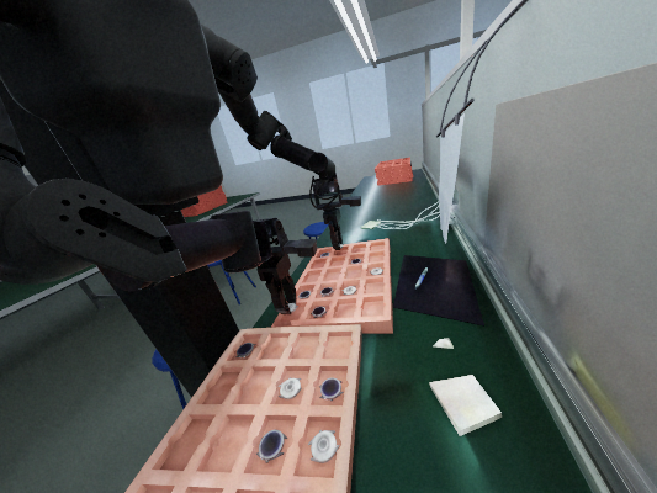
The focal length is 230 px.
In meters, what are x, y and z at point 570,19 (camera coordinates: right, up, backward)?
(0.346, 0.321, -0.296)

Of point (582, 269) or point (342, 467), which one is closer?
point (582, 269)

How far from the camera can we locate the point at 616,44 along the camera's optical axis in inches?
9.11

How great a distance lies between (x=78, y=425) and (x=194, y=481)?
178.2 cm

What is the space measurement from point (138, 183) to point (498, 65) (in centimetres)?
82.7

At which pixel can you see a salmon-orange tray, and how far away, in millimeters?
[237,429], 441 millimeters

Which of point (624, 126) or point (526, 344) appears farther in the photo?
point (526, 344)

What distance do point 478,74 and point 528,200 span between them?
0.501 meters

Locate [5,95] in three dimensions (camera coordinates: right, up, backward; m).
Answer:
(-0.566, 0.269, -0.463)

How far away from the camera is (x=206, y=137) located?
0.522 meters

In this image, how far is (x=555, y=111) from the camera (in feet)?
1.067

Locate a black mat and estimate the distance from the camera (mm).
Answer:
(439, 289), 688 mm

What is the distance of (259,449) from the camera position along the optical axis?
1.292 feet

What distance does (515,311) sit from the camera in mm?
474

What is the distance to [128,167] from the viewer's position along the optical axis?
1.435 ft

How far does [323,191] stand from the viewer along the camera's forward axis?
88.0 cm

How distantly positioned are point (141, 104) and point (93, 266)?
72.09 inches

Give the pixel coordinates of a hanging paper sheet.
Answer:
[446,148]

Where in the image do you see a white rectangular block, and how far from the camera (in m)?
(464, 391), 0.409 m

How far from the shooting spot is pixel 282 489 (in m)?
0.334

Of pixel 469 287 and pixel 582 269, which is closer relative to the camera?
pixel 582 269
